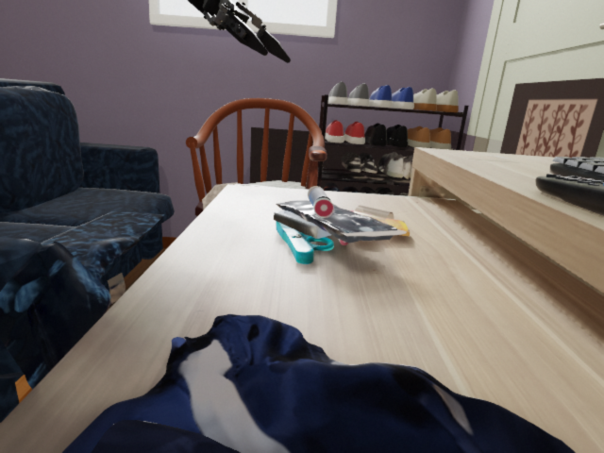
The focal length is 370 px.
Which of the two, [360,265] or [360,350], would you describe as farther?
[360,265]

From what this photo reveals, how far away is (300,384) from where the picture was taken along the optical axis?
176mm

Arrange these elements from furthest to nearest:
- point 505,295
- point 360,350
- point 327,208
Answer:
point 327,208 > point 505,295 > point 360,350

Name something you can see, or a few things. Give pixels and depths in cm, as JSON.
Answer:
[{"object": "teal thread snips", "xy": [298, 239], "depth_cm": 37.3}, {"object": "shiny dark pouch", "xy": [350, 231], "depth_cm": 33.9}, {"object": "remote control", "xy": [574, 194], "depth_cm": 27.9}]

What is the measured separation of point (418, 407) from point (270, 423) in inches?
2.63

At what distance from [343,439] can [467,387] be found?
0.090 metres

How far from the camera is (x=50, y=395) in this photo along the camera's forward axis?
18.1cm

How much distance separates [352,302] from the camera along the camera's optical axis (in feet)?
0.943

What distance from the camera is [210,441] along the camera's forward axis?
13.8cm

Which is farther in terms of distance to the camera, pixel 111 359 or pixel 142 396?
pixel 111 359

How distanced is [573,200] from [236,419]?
11.23 inches

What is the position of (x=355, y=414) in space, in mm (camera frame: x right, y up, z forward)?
(24, -84, 166)

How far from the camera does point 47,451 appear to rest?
154mm

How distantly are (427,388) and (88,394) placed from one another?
165 millimetres

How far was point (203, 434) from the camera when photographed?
14.6cm

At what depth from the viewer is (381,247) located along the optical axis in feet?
1.325

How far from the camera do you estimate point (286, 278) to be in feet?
1.042

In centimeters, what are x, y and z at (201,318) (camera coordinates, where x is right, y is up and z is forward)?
(-6.8, -6.2, 25.3)
